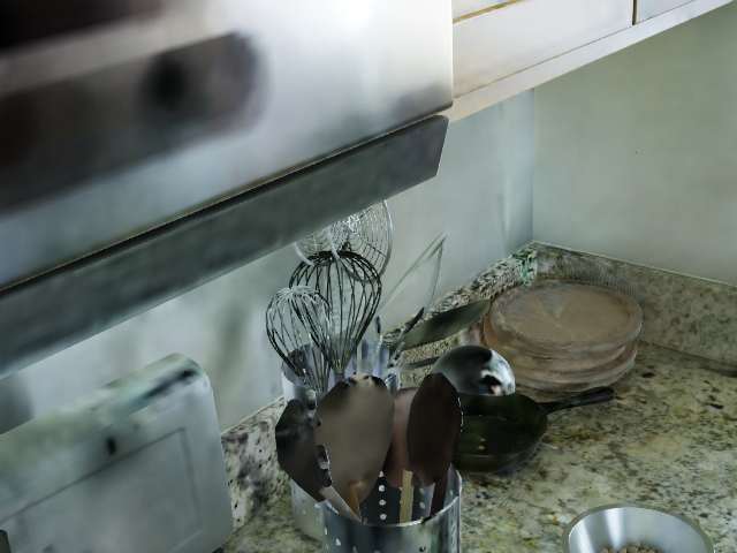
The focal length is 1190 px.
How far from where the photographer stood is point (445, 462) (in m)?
0.961

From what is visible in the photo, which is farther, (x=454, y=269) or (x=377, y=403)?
(x=454, y=269)

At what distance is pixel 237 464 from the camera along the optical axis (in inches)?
48.47

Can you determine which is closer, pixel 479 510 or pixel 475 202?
pixel 479 510

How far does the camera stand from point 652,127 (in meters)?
1.516

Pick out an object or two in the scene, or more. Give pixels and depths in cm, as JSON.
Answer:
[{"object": "dark brown utensil", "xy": [423, 432], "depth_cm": 100.0}, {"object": "large wire whisk", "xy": [340, 369], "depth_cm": 121.6}, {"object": "silver wire strainer", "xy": [390, 227], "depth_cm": 123.2}, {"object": "silver ladle", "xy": [480, 369], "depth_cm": 107.7}, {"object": "brown round board", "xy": [578, 309], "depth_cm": 154.8}]

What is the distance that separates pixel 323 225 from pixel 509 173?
95.7 cm

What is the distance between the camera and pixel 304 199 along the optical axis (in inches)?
25.71

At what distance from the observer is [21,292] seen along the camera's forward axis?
20.08 inches

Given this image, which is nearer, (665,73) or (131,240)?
(131,240)

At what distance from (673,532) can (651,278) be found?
48.4 cm

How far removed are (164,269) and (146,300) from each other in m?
0.017

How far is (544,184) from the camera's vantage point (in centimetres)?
165.1

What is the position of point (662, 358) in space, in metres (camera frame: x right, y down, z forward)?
(0.385, 0.108, 1.562)

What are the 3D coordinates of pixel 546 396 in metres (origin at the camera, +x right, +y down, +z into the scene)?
(0.221, 0.149, 1.483)

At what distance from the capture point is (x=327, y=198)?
67.2cm

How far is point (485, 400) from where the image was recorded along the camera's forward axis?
1.444 metres
